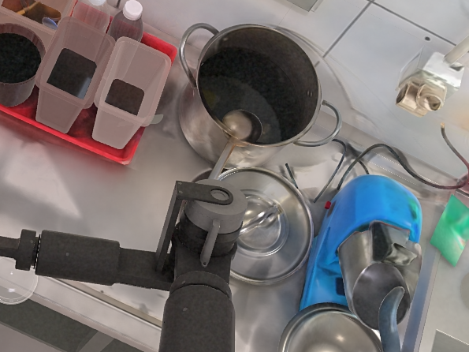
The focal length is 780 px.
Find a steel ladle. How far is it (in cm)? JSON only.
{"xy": [243, 129], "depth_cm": 136.2}
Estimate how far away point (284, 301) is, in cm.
146.3
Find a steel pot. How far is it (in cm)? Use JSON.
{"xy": [229, 73], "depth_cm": 148.1}
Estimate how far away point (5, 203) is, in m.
1.394
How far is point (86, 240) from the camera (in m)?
1.004
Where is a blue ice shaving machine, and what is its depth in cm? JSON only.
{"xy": [378, 257], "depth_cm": 130.4}
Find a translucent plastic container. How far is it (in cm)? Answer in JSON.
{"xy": [79, 67], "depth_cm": 142.5}
